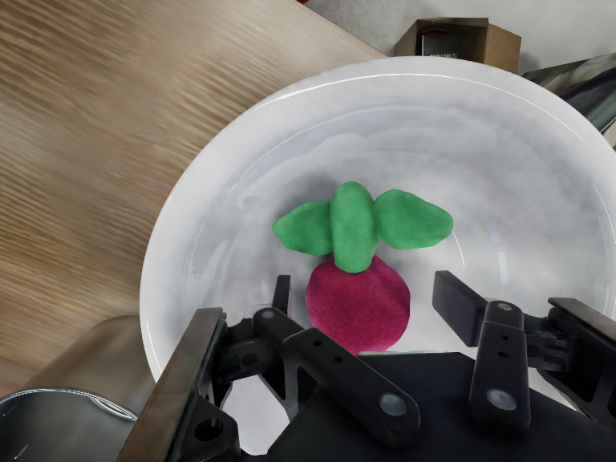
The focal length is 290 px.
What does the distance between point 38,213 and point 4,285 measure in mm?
58

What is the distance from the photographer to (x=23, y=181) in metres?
0.174

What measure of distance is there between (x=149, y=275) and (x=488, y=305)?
0.134 metres

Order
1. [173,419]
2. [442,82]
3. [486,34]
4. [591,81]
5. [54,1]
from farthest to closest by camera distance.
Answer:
[486,34], [591,81], [54,1], [442,82], [173,419]

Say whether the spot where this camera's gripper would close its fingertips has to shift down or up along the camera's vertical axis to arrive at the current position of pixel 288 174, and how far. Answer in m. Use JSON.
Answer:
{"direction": "up", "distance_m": 0.058}

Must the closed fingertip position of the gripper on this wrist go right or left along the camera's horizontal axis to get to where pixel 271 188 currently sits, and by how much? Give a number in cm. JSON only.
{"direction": "left", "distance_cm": 4.7}

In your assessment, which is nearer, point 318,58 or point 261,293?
point 318,58

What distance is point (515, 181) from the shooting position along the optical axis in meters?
0.134

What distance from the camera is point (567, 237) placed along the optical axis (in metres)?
0.130

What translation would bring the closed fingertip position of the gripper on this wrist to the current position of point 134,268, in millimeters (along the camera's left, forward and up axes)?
(141, 20, 5)

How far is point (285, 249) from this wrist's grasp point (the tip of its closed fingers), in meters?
0.048

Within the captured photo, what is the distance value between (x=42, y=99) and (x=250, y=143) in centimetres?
14.7

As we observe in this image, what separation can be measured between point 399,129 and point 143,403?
7.13 inches

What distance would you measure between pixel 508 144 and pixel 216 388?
0.477 feet

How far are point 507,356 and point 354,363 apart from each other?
4.4 cm

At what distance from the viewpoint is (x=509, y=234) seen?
15.6 centimetres

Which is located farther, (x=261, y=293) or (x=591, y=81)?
(x=591, y=81)

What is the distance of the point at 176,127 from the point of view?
0.167m

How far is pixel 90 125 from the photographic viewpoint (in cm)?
16.7

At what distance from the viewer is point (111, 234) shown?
183mm

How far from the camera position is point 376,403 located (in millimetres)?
67

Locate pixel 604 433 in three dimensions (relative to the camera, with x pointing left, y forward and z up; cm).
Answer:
(-6.7, 6.6, -4.6)

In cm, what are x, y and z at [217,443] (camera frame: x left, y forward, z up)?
(1.9, 6.2, -4.5)

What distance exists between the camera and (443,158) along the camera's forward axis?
0.146m

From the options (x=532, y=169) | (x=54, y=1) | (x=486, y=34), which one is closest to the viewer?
(x=532, y=169)

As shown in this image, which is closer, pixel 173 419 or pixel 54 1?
pixel 173 419

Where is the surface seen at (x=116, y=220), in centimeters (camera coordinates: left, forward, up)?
(11.8, 18.1, 0.6)
